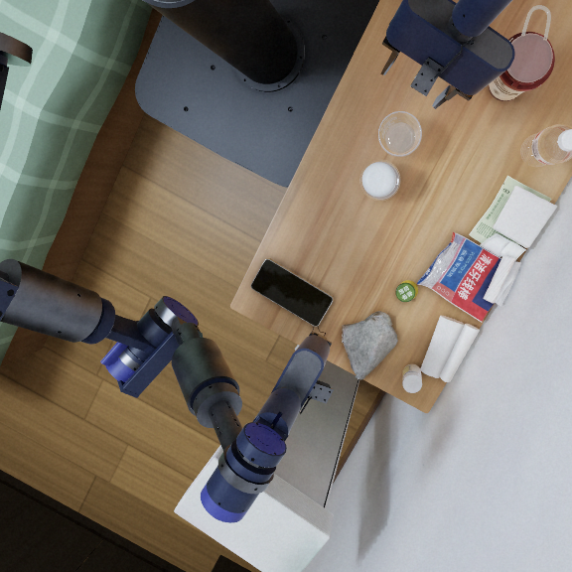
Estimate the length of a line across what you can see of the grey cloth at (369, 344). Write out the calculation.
Real size ≈ 11.0 cm
Edges: (347, 354), (397, 334)
Size in pixels = sqrt((397 - 347)^2 + (354 - 334)^2) = 54 px
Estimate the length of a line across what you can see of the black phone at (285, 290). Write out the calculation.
Real size ≈ 16.4 cm
Edges: (257, 273), (325, 314)
Size in pixels = sqrt((325 - 257)^2 + (314 - 273)^2) = 79 px
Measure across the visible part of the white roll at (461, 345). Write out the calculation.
Real size ≈ 12.5 cm
Edges: (444, 381), (472, 325)
Size in pixels = sqrt((472 - 444)^2 + (381 - 325)^2) = 63 px
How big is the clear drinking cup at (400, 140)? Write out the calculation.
Real size ≈ 8.3 cm
Edges: (400, 111), (400, 156)
Size in pixels = 156 - 111 = 45 px
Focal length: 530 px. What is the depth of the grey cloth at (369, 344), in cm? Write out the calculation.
Depth = focal length * real size / size in pixels = 530 * 11.0 / 54 = 108.0 cm
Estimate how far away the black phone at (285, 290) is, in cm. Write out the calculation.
Depth = focal length * real size / size in pixels = 530 * 16.4 / 79 = 110.0 cm
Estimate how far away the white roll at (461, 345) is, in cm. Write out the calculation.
Depth = focal length * real size / size in pixels = 530 * 12.5 / 63 = 105.2 cm
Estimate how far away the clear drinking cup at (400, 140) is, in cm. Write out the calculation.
Depth = focal length * real size / size in pixels = 530 * 8.3 / 45 = 97.8 cm
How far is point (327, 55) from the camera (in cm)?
133.4
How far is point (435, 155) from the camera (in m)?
1.024
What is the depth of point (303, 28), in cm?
132.8
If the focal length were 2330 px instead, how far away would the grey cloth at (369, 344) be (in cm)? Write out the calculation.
Depth = focal length * real size / size in pixels = 2330 * 11.0 / 54 = 474.6 cm
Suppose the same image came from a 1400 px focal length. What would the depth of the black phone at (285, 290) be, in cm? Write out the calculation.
Depth = focal length * real size / size in pixels = 1400 * 16.4 / 79 = 290.6 cm
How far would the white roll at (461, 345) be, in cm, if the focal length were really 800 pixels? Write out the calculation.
Depth = focal length * real size / size in pixels = 800 * 12.5 / 63 = 158.7 cm
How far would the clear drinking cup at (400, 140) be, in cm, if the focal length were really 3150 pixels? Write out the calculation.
Depth = focal length * real size / size in pixels = 3150 * 8.3 / 45 = 581.0 cm
